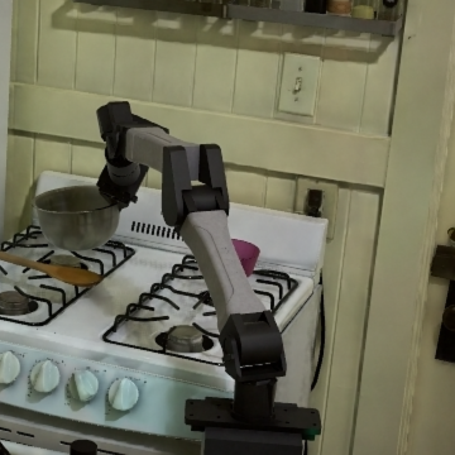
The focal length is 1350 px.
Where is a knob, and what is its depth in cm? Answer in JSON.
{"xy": [8, 372], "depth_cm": 225.9}
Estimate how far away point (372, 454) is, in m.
2.747
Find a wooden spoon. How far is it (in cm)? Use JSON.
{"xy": [75, 273], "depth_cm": 245.8}
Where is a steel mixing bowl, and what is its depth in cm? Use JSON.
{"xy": [61, 214], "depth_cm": 249.9}
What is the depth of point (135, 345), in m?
2.306
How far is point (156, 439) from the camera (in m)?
2.242
